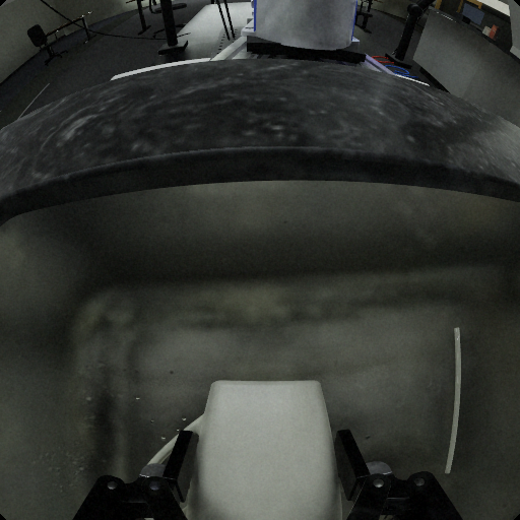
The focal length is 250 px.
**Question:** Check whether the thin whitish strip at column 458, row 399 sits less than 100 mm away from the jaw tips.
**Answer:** No

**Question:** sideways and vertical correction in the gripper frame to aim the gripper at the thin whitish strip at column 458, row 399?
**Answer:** 184 mm to the right, then 32 mm down

